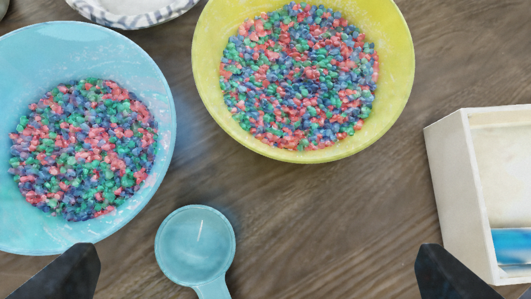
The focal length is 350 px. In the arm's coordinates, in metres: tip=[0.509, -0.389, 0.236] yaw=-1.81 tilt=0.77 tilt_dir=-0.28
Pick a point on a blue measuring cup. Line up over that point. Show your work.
Blue measuring cup: at (191, 242)
Spot straight below the gripper: (254, 234)
Gap right in the image ≈ -0.054 m
Gap up in the image ≈ -0.006 m
Image right, in the arm's axes = (cos(yaw), sin(yaw)) = (cos(-1.81), sin(-1.81)) = (-0.237, -0.972)
Image up, in the arm's axes = (-sin(yaw), cos(yaw)) = (0.972, -0.237)
Move = gap right · image right + gap up · image up = -0.054 · (-0.237, -0.972) + (-0.006) · (0.972, -0.237) = (0.007, 0.054) m
Target = tip + move = (0.509, -0.389) + (0.007, 0.054) = (0.516, -0.335) m
Length of the move = √(0.007² + 0.054²) = 0.054 m
Lined up already (within 0.02 m)? 0.054 ≥ 0.02, so no
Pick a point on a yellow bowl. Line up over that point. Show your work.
Yellow bowl: at (384, 14)
Spot straight below the gripper: (254, 234)
Gap right in the image ≈ 0.108 m
Gap up in the image ≈ 0.181 m
Image right, in the arm's axes = (cos(yaw), sin(yaw)) = (cos(-1.81), sin(-1.81)) = (-0.237, -0.972)
Image up, in the arm's axes = (-sin(yaw), cos(yaw)) = (0.972, -0.237)
Move = gap right · image right + gap up · image up = 0.108 · (-0.237, -0.972) + 0.181 · (0.972, -0.237) = (0.150, -0.148) m
Target = tip + move = (0.509, -0.389) + (0.150, -0.148) = (0.659, -0.537) m
Length of the move = √(0.150² + (-0.148)²) = 0.211 m
Lined up already (within 0.02 m)? 0.211 ≥ 0.02, so no
